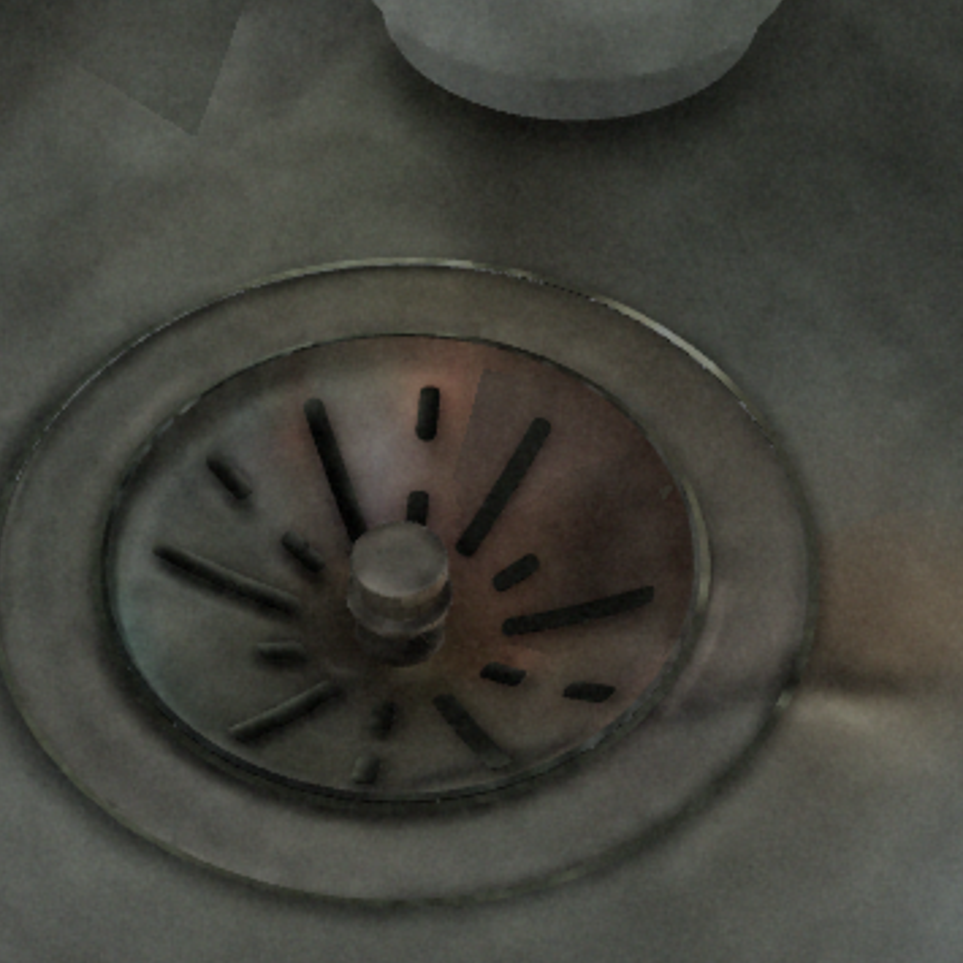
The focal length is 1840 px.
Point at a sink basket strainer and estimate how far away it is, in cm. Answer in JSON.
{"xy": [329, 527], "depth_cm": 28.5}
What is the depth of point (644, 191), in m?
0.30
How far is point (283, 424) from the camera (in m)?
0.29
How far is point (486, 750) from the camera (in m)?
0.25
